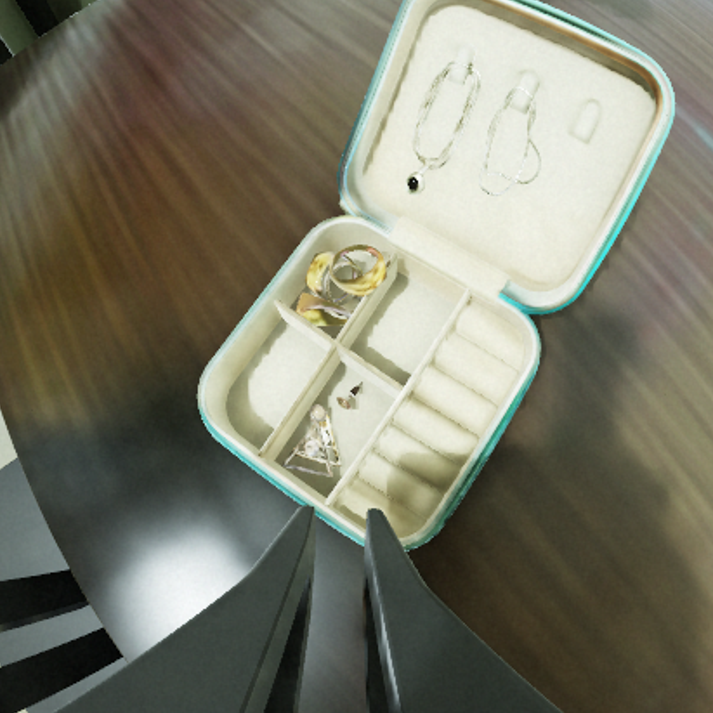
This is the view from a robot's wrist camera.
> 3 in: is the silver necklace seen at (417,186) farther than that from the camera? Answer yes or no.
yes
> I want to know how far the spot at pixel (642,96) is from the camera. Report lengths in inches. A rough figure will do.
5 in
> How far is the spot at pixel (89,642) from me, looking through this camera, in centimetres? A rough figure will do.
50 cm
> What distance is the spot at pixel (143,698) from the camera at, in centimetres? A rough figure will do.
4 cm
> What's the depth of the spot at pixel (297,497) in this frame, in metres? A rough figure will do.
0.16 m
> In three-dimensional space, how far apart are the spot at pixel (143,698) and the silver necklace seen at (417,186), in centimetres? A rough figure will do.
17 cm
